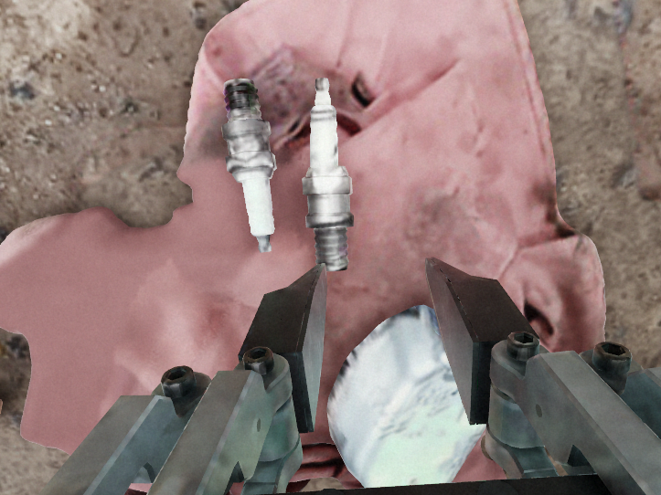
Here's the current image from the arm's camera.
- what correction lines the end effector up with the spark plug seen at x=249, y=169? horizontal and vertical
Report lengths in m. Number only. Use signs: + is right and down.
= [-0.050, -0.024]
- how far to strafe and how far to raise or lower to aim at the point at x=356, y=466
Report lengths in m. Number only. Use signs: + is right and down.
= [-0.006, +0.106]
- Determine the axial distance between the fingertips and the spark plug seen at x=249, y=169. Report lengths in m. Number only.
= 0.047
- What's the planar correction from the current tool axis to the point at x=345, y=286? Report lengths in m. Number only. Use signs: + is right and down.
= [-0.011, +0.031]
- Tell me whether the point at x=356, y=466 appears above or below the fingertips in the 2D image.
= below
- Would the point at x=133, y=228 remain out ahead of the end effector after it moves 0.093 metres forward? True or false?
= false
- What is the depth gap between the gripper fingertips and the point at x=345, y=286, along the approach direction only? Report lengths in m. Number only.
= 0.050
